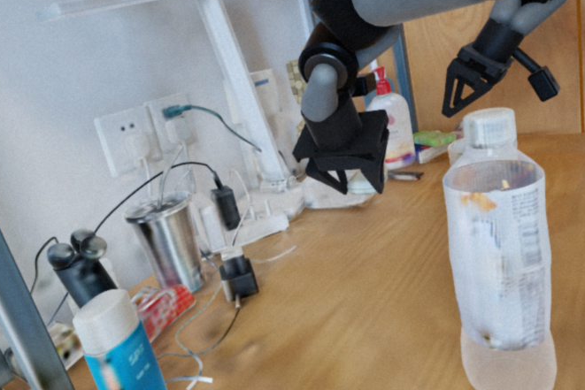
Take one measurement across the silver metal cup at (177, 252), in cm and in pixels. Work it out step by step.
True size ≈ 6.5 cm
Edge pixels: (148, 262), (198, 246)
Size in the image = √((198 − 148)² + (262 − 246)²) = 52 px
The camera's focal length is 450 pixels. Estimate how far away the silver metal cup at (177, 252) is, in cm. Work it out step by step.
Distance from the camera = focal length × true size / size in the image = 450 × 6.5 / 52 = 56.2 cm
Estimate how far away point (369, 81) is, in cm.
54.8
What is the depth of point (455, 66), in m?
0.65
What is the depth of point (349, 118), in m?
0.48
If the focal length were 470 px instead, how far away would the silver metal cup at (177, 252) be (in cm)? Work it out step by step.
Distance from the camera = focal length × true size / size in the image = 470 × 6.5 / 52 = 58.8 cm
